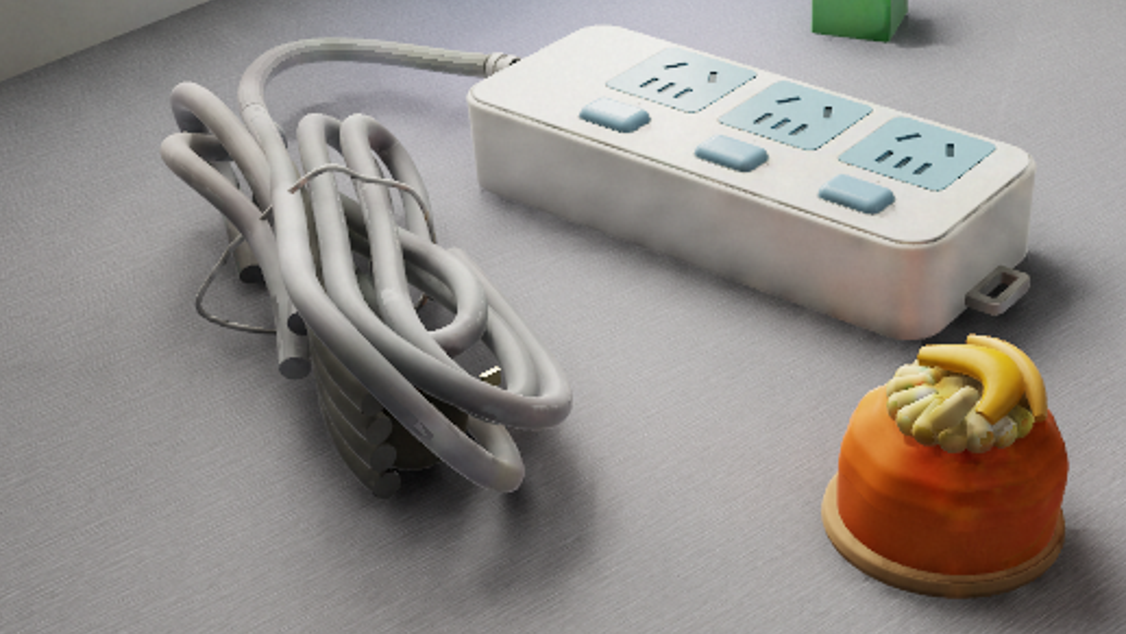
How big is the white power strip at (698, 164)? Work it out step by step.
Physical size ≈ 17.2 cm
Opposite edges: (468, 95), (1019, 262)
Apparent size = √((1019 − 468)² + (262 − 95)²) = 576 px
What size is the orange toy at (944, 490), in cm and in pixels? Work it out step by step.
Physical size ≈ 5.9 cm
Opposite edges: (938, 596), (954, 344)
Apparent size = √((954 − 938)² + (596 − 344)²) = 253 px
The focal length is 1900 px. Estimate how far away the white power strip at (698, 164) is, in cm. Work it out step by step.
Distance = focal length × physical size / apparent size = 1900 × 17.2 / 576 = 56.7 cm
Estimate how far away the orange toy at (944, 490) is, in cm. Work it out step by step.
Distance = focal length × physical size / apparent size = 1900 × 5.9 / 253 = 44.3 cm
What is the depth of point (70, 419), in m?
0.49
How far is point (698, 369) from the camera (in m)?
0.51
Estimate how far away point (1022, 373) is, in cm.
43.2
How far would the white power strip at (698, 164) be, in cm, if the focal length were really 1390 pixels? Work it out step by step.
Distance = focal length × physical size / apparent size = 1390 × 17.2 / 576 = 41.5 cm
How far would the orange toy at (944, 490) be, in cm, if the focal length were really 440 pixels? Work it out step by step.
Distance = focal length × physical size / apparent size = 440 × 5.9 / 253 = 10.3 cm
